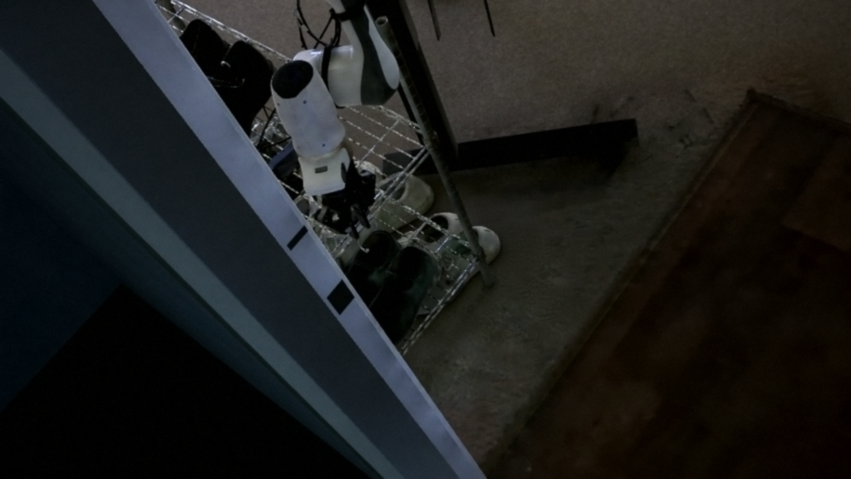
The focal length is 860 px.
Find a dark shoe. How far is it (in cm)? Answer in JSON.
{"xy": [409, 270], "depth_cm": 198.1}
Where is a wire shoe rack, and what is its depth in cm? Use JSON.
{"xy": [477, 249], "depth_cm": 197.3}
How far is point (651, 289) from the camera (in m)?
2.006
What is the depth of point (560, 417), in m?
1.902
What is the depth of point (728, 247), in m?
2.011
